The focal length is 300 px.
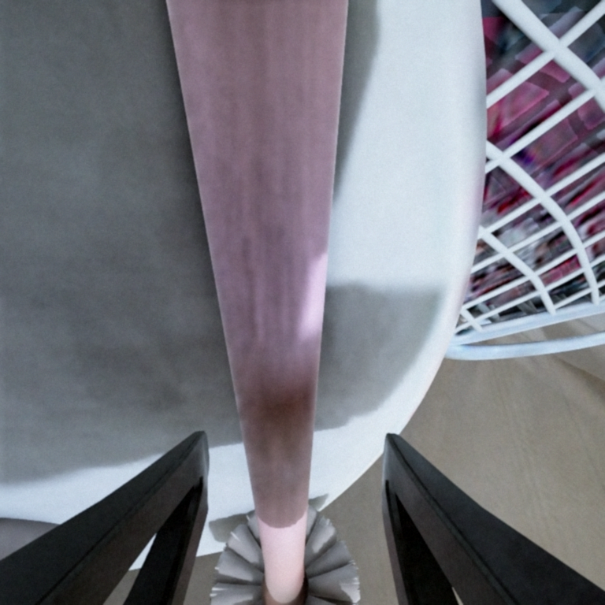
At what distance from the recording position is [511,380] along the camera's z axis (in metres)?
0.49

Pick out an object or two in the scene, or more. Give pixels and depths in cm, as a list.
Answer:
- pink handled brush (262, 179): 3.5 cm
- white lattice (566, 60): 12.2 cm

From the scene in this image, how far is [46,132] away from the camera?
4.4cm

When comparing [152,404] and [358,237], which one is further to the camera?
[152,404]

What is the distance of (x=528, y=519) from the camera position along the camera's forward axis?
0.35m

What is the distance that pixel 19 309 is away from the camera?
0.06 meters

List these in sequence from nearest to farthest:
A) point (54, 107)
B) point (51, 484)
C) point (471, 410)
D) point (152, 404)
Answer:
point (54, 107)
point (152, 404)
point (51, 484)
point (471, 410)

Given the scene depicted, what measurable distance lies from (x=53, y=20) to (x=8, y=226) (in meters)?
0.03

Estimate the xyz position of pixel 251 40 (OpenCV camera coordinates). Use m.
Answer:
(-0.005, -0.025, 0.028)

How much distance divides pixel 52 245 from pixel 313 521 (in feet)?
0.62

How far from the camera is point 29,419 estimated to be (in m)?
0.09

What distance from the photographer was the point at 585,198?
19.9cm

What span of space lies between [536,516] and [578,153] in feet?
1.32

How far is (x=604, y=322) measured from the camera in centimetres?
44.0

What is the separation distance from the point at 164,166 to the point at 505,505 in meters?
0.49

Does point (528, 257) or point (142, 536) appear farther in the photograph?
point (528, 257)

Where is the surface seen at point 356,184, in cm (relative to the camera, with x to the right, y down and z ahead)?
(1.1, -2.4, 6.0)

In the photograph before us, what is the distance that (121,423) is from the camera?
9.4 centimetres
